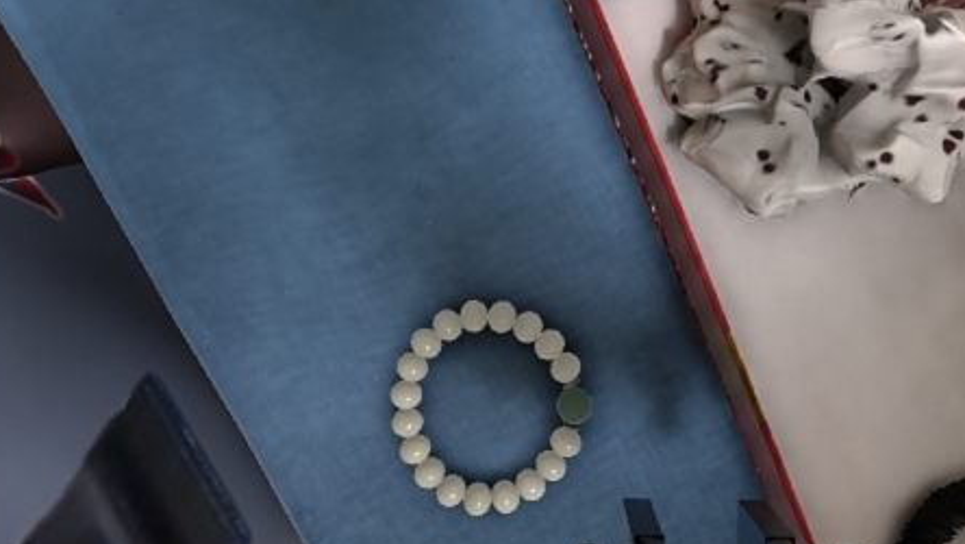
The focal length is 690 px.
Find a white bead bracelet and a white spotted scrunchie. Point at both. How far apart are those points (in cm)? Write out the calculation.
White bead bracelet: at (414, 449), depth ≈ 22.1 cm
White spotted scrunchie: at (781, 94), depth ≈ 19.2 cm
Gap across the image ≈ 15.1 cm
Depth gap = 22.1 - 19.2 = 2.9 cm
Distance = √(gap across the image² + depth gap²) = √(15.1² + 2.9²) = 15.4 cm
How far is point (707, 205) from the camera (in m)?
0.226
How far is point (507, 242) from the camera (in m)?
0.230
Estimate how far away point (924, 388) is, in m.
0.226
